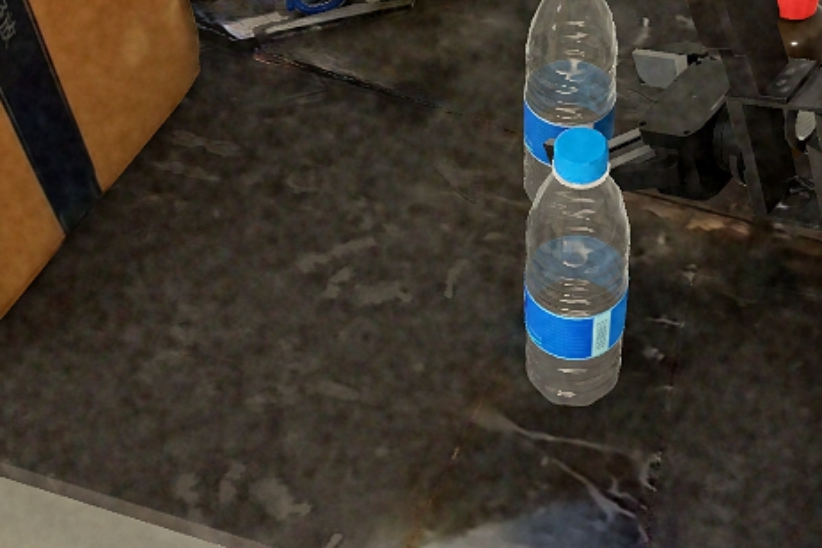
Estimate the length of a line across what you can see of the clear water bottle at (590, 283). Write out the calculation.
True span ≈ 6.3 cm
Endpoints: (523, 281), (628, 285)
Apparent span = sqrt((628 - 523)^2 + (285 - 281)^2) = 105 px
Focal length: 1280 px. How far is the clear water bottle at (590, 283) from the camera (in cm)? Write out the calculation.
Depth = focal length * true span / apparent span = 1280 * 6.3 / 105 = 76.8 cm
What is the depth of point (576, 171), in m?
0.685
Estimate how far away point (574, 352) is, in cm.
78.7
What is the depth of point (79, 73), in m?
0.881
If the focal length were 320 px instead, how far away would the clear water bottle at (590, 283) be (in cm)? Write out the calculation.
Depth = focal length * true span / apparent span = 320 * 6.3 / 105 = 19.2 cm
